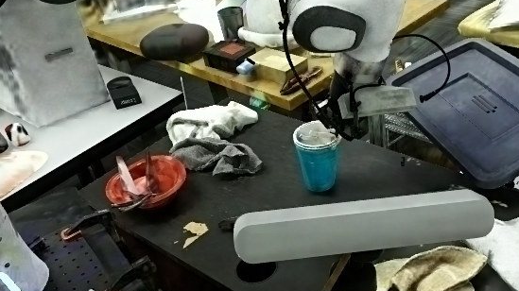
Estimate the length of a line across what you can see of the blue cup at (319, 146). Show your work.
Actual span ≈ 13.9 cm
Edges: (312, 120), (330, 187)
Span in pixels = √((330 - 312)² + (187 - 120)²) = 69 px
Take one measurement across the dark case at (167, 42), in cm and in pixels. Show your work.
Actual span ≈ 21.1 cm
Edges: (139, 46), (208, 37)
Span in pixels = √((208 - 139)² + (46 - 37)²) = 70 px
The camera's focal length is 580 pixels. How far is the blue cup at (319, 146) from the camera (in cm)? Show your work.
Depth = focal length × actual span / span in pixels = 580 × 13.9 / 69 = 116.8 cm
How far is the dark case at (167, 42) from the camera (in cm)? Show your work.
Depth = focal length × actual span / span in pixels = 580 × 21.1 / 70 = 174.8 cm
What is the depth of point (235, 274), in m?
1.044
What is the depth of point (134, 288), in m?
1.033
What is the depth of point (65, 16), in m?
1.653
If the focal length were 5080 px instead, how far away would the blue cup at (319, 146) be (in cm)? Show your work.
Depth = focal length × actual span / span in pixels = 5080 × 13.9 / 69 = 1023.4 cm
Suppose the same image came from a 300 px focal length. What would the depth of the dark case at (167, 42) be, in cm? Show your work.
Depth = focal length × actual span / span in pixels = 300 × 21.1 / 70 = 90.4 cm
